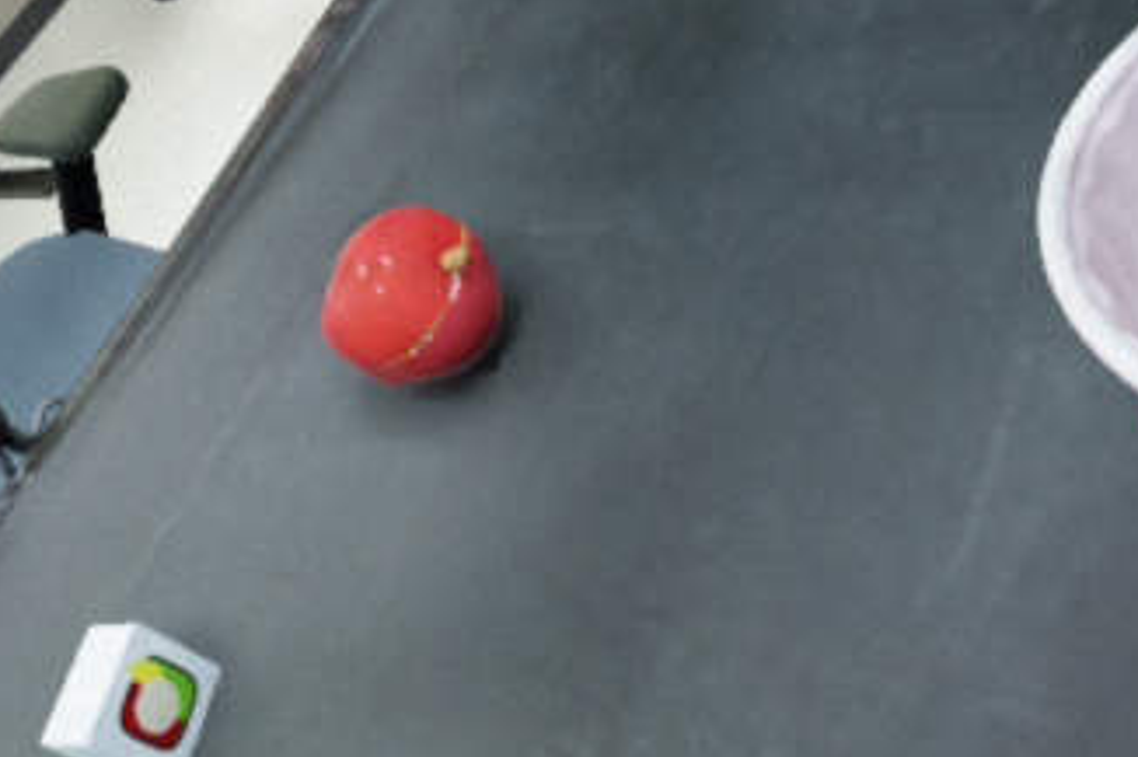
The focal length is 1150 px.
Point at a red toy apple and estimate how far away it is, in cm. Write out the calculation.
Position in the image: (396, 319)
Edges: (352, 364), (429, 210)
Size in the image = sqrt((429 - 352)^2 + (364 - 210)^2) = 172 px
Physical size: about 5.6 cm
Distance from the camera = focal length * physical size / size in the image = 1150 * 5.6 / 172 = 37.4 cm
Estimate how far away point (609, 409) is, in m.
0.35
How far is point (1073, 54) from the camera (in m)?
0.34
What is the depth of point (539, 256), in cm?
40.8
